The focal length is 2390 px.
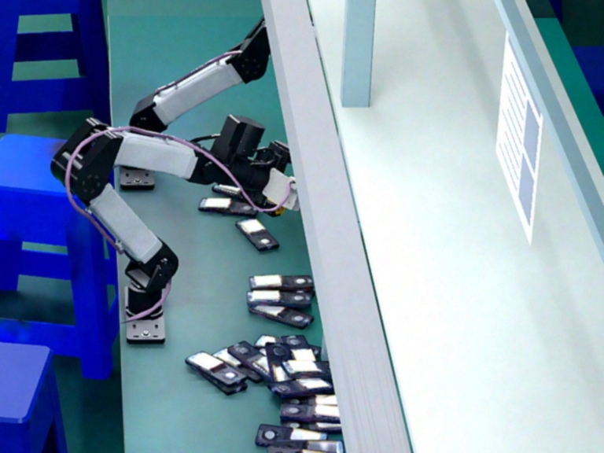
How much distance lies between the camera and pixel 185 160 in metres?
4.257

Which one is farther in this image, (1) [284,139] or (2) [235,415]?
(1) [284,139]

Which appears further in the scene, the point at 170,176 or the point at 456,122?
the point at 170,176

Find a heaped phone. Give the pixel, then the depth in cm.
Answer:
(308, 370), 418.2 cm

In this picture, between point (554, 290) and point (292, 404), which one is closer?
point (554, 290)

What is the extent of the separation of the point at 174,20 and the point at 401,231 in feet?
7.040

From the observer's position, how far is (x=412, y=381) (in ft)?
10.624

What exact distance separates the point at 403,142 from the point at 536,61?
719 millimetres

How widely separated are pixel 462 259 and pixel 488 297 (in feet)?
0.385

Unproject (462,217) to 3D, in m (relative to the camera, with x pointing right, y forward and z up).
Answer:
(0.246, 3.677, 0.014)

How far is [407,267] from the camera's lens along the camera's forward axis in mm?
3525

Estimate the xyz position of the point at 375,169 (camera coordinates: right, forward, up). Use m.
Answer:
(0.117, 3.813, 0.091)

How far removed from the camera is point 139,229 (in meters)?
4.275

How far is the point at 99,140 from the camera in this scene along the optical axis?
13.587 feet

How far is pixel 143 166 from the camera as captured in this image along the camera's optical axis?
421.8cm

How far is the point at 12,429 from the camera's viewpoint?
4564 millimetres

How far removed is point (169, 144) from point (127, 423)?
51.3 centimetres

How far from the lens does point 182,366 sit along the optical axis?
425.3cm
